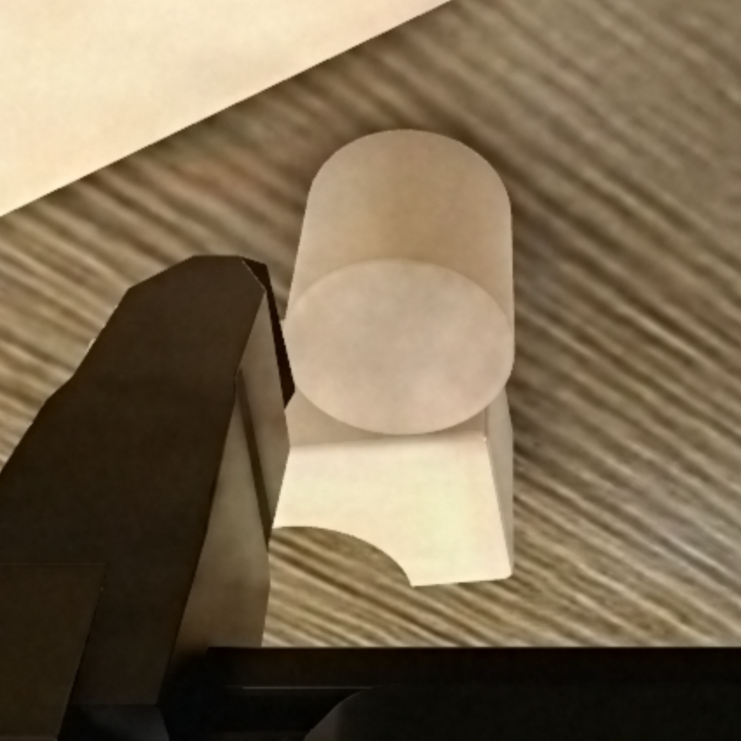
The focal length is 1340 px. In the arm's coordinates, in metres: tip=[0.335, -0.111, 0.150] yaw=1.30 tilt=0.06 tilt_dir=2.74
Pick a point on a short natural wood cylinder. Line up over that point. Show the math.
Short natural wood cylinder: at (436, 278)
Where the gripper would land: (531, 60)
Gap right in the picture: about -0.011 m
Gap up in the picture: about -0.012 m
Picture right, in the arm's axes = (cos(yaw), sin(yaw)) = (cos(1.30), sin(1.30)) = (0.267, 0.964)
Picture up, in the arm's axes = (-sin(yaw), cos(yaw)) = (-0.964, 0.267)
Move = gap right * picture right + gap up * picture up = -0.011 * (0.267, 0.964) + (-0.012) * (-0.964, 0.267) = (0.009, -0.014) m
Target = tip + move = (0.335, -0.111) + (0.009, -0.014) = (0.344, -0.125) m
Distance to move = sqrt(0.009^2 + (-0.014)^2) = 0.017 m
Lined up before moving (within 0.02 m)? 0.017 < 0.02, so yes
